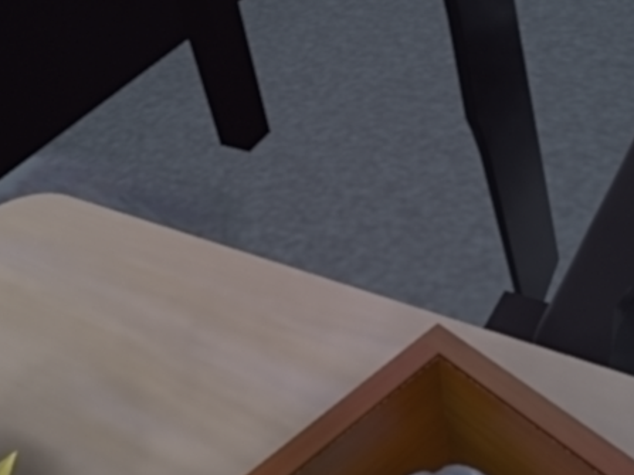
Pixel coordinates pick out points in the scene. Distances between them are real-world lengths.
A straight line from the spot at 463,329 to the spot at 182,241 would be 4.1 in long.
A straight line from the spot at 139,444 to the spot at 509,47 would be 14.7 in long.
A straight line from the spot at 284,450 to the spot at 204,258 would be 5.1 in long.
